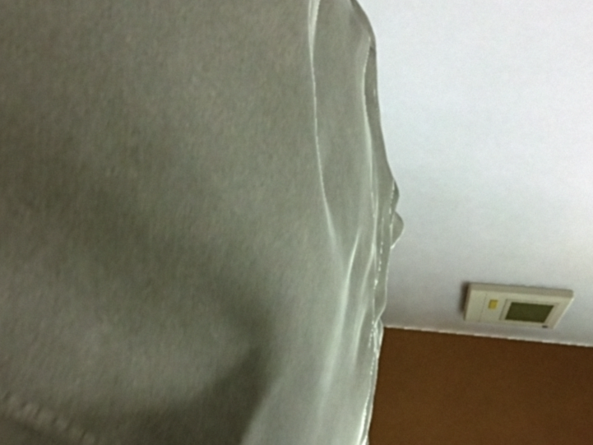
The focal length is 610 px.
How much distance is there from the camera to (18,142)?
7.8 centimetres

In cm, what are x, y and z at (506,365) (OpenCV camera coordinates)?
(33.2, 22.7, 95.2)

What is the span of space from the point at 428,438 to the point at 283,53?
911 mm

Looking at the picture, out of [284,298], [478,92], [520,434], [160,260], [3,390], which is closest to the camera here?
[3,390]

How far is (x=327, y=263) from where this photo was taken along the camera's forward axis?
0.163 metres

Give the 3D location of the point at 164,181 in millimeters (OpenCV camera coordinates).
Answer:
(-21, -7, 101)

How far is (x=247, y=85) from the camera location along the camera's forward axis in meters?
0.121

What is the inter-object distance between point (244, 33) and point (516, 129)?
410mm

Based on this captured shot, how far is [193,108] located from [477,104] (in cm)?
39.5

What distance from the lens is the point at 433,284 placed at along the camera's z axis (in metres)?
0.811

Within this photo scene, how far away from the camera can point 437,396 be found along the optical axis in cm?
95.5

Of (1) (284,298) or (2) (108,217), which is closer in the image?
(2) (108,217)

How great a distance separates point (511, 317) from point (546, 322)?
49mm

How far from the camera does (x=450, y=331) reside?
990mm

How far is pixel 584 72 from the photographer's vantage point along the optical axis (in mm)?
418

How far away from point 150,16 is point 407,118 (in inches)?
16.28

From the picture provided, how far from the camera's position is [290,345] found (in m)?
0.149

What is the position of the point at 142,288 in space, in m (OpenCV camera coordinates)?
(-0.024, 0.010, 0.094)

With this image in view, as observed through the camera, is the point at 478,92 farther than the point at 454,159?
No

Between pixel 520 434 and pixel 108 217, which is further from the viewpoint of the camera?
pixel 520 434

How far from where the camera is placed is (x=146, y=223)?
0.315ft

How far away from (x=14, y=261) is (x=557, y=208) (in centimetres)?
58.2

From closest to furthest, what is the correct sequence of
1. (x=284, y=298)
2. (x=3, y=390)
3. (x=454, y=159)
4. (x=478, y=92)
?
(x=3, y=390) < (x=284, y=298) < (x=478, y=92) < (x=454, y=159)
